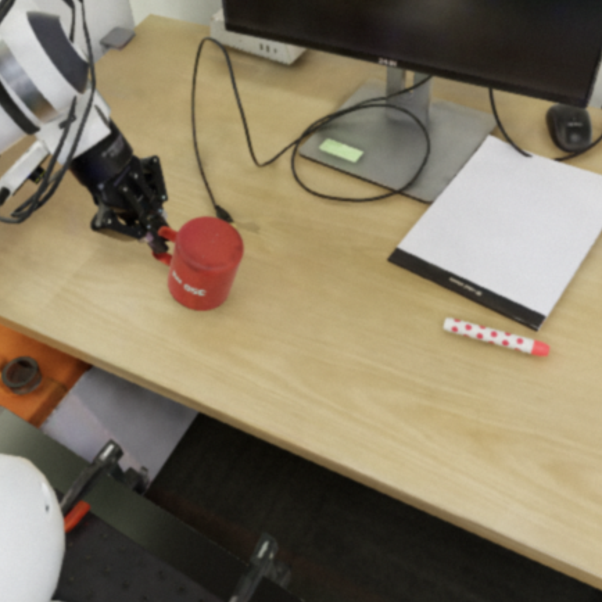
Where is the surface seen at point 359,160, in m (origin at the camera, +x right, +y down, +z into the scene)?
(0.091, -0.218, 1.100)

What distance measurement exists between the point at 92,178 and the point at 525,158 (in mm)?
642

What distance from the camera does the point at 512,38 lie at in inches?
34.22

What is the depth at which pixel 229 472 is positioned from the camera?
1607mm

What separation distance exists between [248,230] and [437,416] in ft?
1.267

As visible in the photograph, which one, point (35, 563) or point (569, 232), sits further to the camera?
point (569, 232)

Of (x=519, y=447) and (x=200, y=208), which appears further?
(x=200, y=208)

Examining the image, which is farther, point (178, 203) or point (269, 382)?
point (178, 203)

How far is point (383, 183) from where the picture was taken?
1.064 meters

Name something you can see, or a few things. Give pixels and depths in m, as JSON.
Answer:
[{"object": "white notepad", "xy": [520, 246], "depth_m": 0.971}, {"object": "black cable", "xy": [218, 210], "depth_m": 1.042}, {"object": "red mug", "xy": [215, 243], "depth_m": 0.860}, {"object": "tape roll", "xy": [20, 369], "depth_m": 1.161}, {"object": "black computer mouse", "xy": [572, 133], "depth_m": 1.074}]

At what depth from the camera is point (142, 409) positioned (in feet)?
4.670

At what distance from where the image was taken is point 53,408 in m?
1.154

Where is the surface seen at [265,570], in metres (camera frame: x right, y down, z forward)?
(-0.035, 0.262, 0.703)

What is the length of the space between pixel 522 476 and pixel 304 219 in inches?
18.18

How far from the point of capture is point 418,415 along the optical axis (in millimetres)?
833

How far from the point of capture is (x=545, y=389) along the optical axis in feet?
2.772

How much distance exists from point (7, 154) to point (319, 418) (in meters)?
0.728

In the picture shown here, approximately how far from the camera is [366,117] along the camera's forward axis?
1164 millimetres
